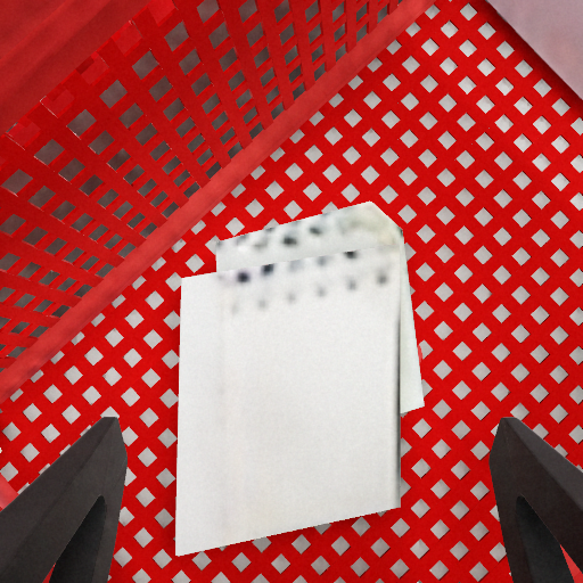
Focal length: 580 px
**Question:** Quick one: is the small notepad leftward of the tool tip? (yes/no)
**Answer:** yes

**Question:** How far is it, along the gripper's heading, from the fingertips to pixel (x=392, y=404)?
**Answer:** approximately 0.029 metres

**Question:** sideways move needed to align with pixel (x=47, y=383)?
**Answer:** 0.075 metres left

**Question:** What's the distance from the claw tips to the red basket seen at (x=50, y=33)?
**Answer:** approximately 0.087 metres

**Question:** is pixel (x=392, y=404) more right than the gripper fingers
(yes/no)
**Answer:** yes

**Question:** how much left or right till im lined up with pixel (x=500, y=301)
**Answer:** 0.058 metres right

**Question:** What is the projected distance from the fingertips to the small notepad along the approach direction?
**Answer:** approximately 0.034 metres

